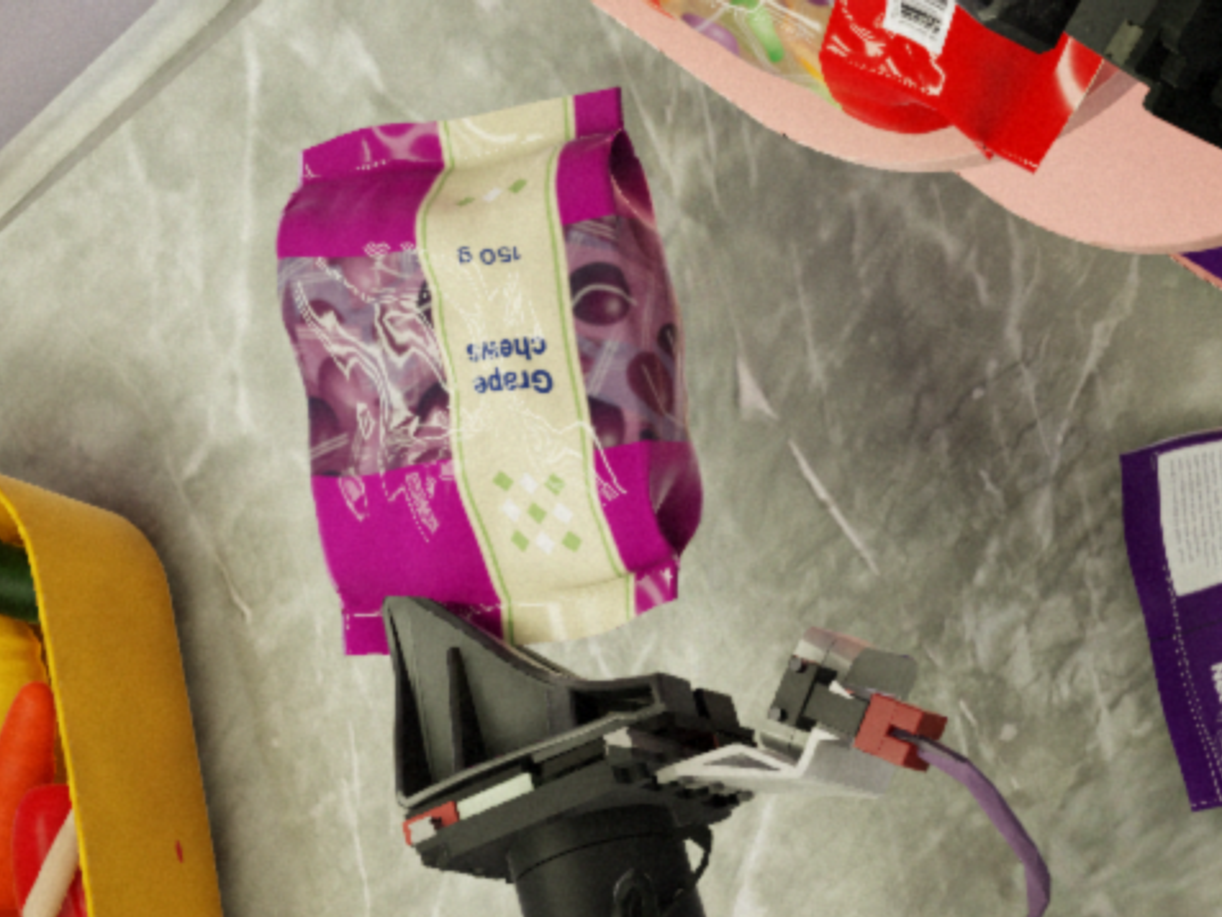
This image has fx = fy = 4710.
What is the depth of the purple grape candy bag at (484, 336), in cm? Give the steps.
Physical span ≈ 17.3 cm
Endpoints: (449, 120), (536, 644)
Apparent span = √((536 - 449)² + (644 - 120)²) = 531 px
Distance from the camera = focal length × physical span / apparent span = 4710 × 17.3 / 531 = 153.5 cm
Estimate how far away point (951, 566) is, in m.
1.693
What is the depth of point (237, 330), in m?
1.864
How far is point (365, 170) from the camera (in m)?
1.557
